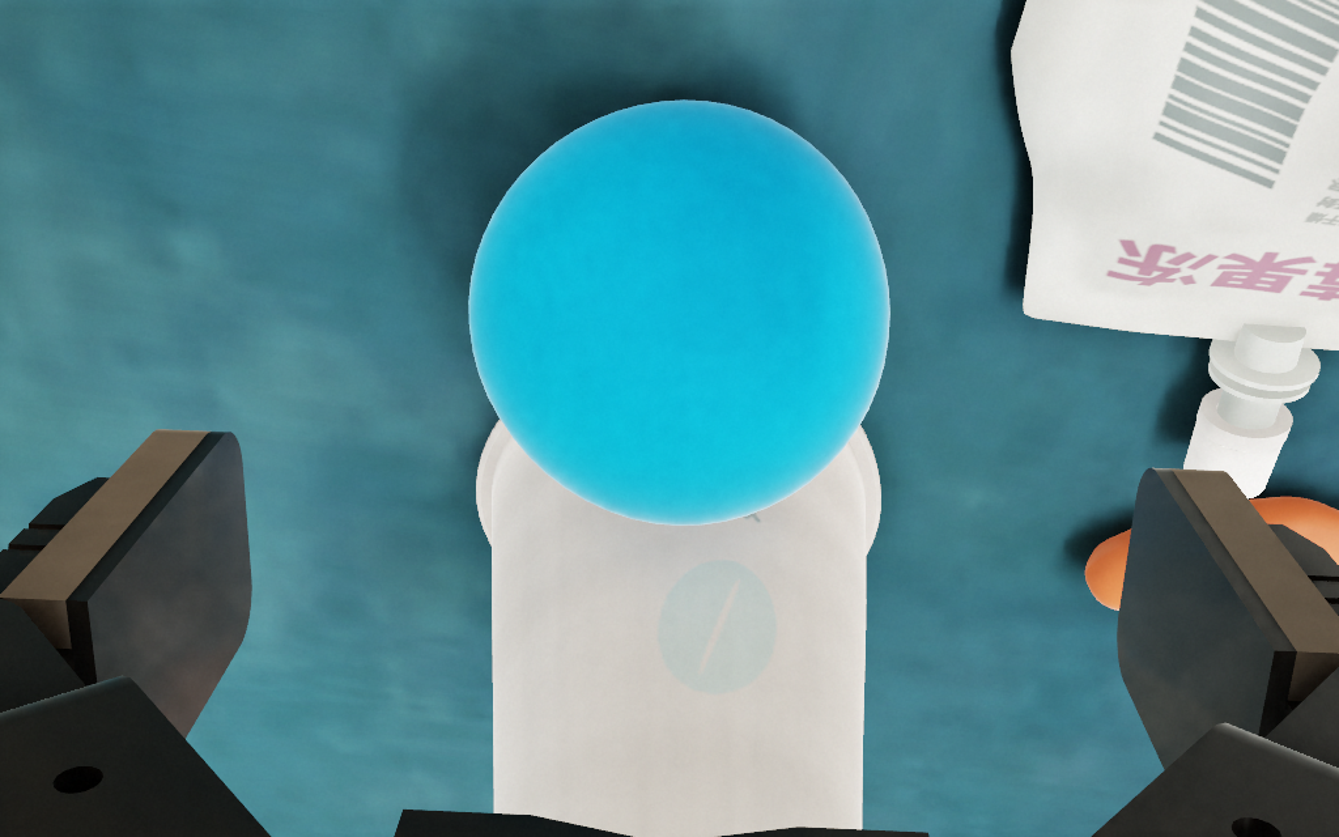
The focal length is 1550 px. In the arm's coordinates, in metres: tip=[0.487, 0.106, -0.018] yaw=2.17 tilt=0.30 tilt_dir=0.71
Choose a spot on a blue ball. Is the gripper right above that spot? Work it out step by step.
Blue ball: at (676, 290)
Where the gripper would land: (684, 199)
Gap right in the image ≈ -0.001 m
Gap up in the image ≈ -0.008 m
Image right, in the arm's axes = (cos(yaw), sin(yaw)) = (cos(2.17), sin(2.17)) = (-0.564, 0.826)
Image up, in the arm's axes = (-sin(yaw), cos(yaw)) = (-0.826, -0.564)
Move = gap right × image right + gap up × image up = -0.001 × (-0.564, 0.826) + (-0.008) × (-0.826, -0.564) = (0.007, 0.004) m
New position = tip + move = (0.487, 0.106) + (0.007, 0.004) = (0.494, 0.110) m
Distance to move = √(0.007² + 0.004²) = 0.008 m
Lined up (within 0.02 m)? 0.008 < 0.02, so yes
